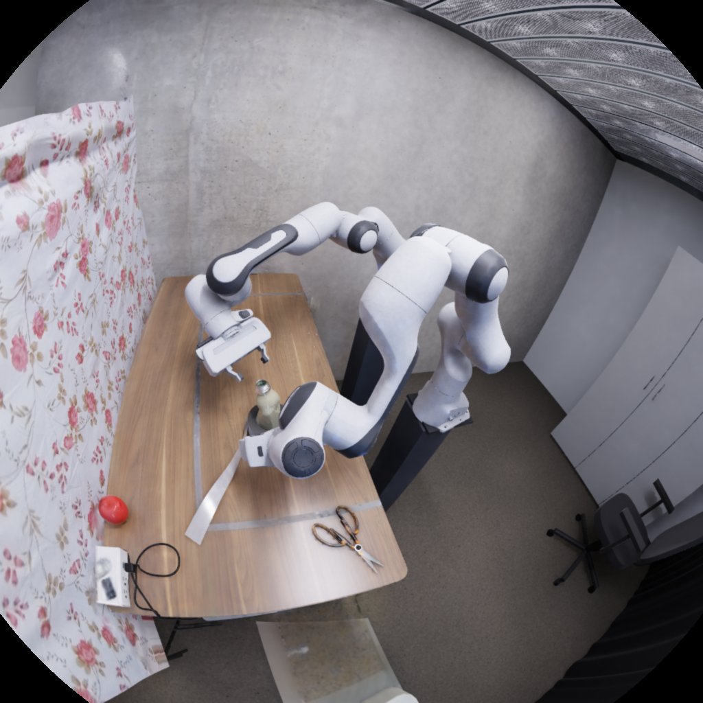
Input: I want to know how far the scissors at (344, 542) is from the camera. In m, please.
Output: about 0.62 meters
Input: distance camera the point at (454, 601)
In m, please.
Output: about 1.15 meters
Input: the depth at the point at (509, 627) in m?
Output: about 1.00 meters
Input: From the camera, how far is the white power strip box at (106, 574) in m?
Output: about 0.37 meters
Input: 0.3 meters: is the red round fruit at (110, 513) farther than that from the camera?
Output: yes
